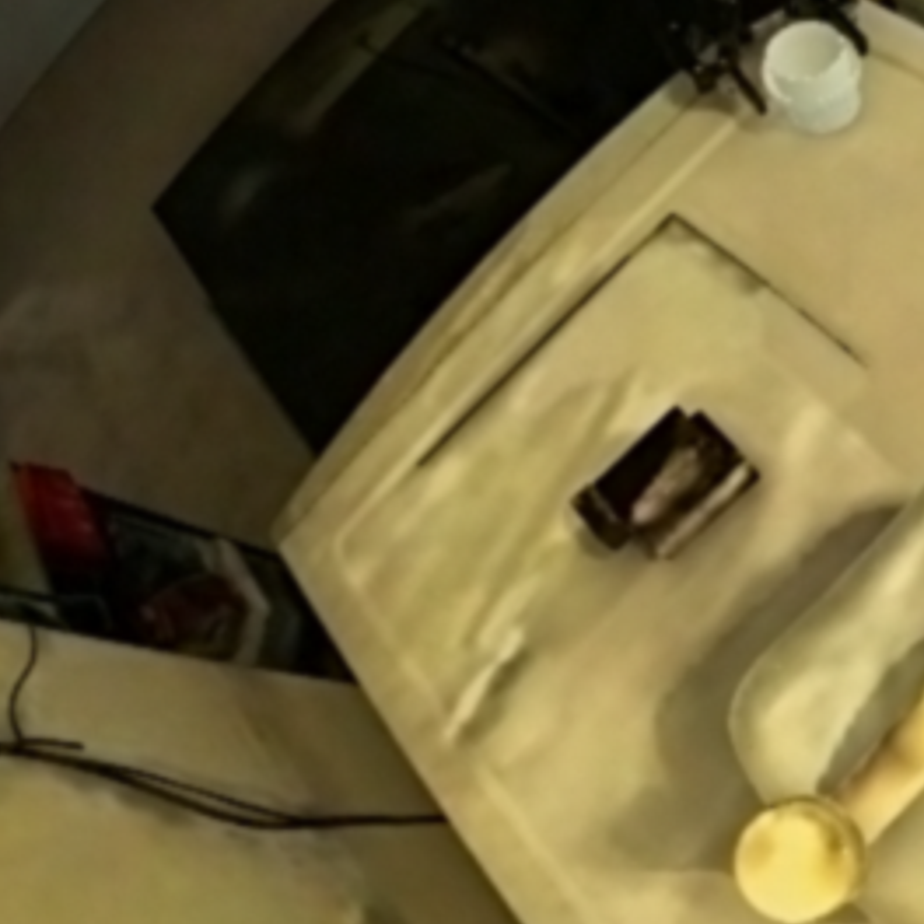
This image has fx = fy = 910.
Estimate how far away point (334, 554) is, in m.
0.73
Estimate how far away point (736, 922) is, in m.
0.51
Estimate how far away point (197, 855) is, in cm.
55.5
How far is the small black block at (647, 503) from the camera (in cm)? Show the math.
Actual span ≈ 10.4 cm
Edge pixels: (605, 543), (723, 435)
Apparent span = √((723 - 605)² + (543 - 435)²) = 160 px
Depth = focal length × actual span / apparent span = 910 × 10.4 / 160 = 59.1 cm
